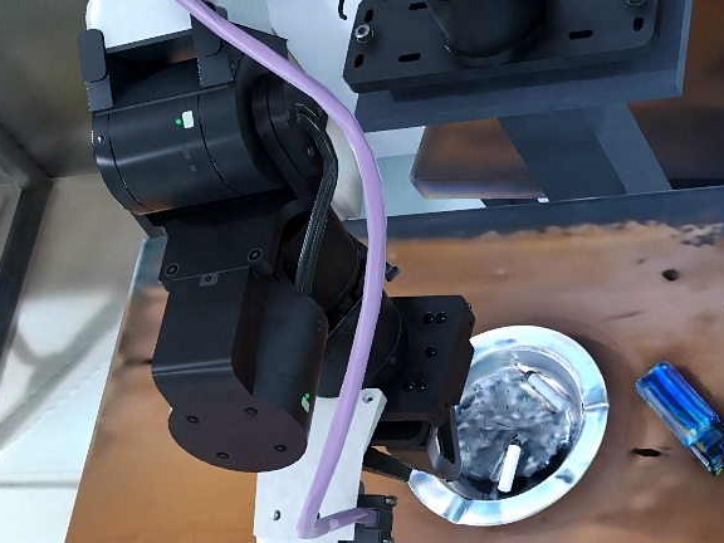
Relative to the camera, the blue lighter located at (680,410) sits at a depth of 99.7 cm.
Measured from the camera, the white cigarette butt located at (508,477) is 101.8 cm away.
The segment joining the white cigarette butt located at (508,477) and the blue lighter located at (680,410) has a length of 9.7 cm.
Seen from the camera, the spot at (370,111) lies at a depth of 120.8 cm.
Going straight from the spot at (257,194) to the spot at (250,130) covers 4.7 cm.
